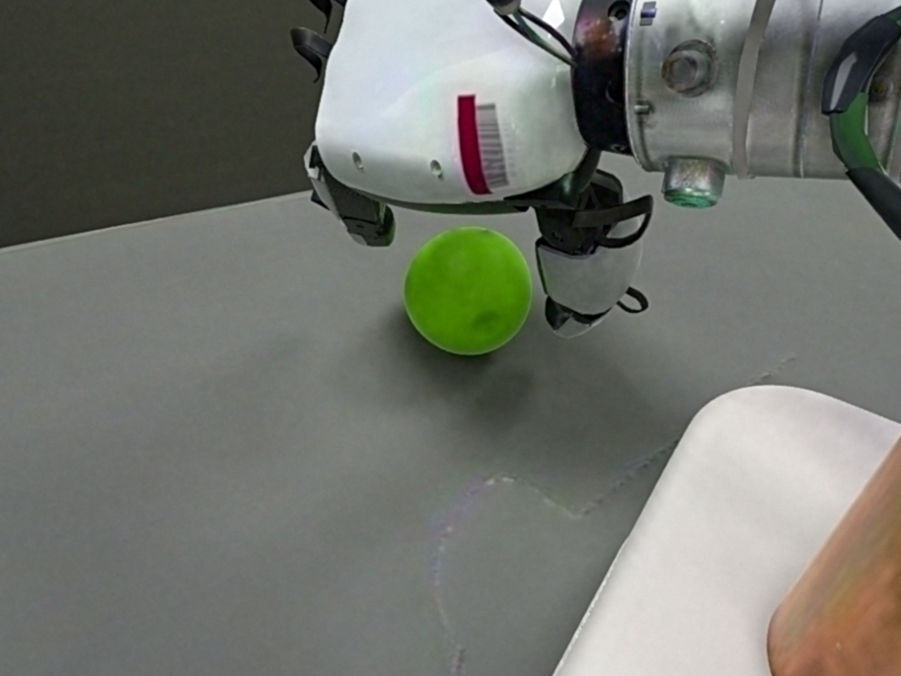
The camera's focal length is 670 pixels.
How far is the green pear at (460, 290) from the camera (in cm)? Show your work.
Physical span ≈ 6.1 cm
Endpoints: (403, 290), (531, 290)
Span in pixels = 531 − 403 = 128 px
Depth = focal length × physical span / span in pixels = 670 × 6.1 / 128 = 31.9 cm
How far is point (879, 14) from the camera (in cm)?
13.9
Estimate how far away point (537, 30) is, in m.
0.180
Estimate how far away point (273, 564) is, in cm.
25.2
